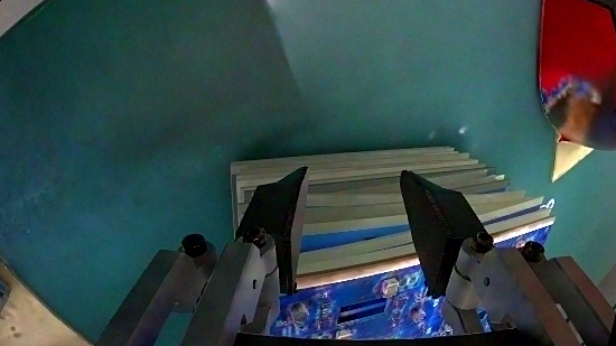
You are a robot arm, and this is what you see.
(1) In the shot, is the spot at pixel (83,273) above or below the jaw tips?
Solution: Below
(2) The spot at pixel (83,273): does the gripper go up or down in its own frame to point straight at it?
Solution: Down
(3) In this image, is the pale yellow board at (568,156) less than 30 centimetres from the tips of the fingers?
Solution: No
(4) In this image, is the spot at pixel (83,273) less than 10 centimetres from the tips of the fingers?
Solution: No
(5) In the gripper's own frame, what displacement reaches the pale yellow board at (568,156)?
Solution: 29.1 centimetres right, 5.4 centimetres down, 19.9 centimetres forward
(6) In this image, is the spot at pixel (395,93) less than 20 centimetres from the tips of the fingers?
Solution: Yes
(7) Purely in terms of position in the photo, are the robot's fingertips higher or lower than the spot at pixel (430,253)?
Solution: Higher
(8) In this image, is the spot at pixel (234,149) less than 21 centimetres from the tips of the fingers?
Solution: Yes
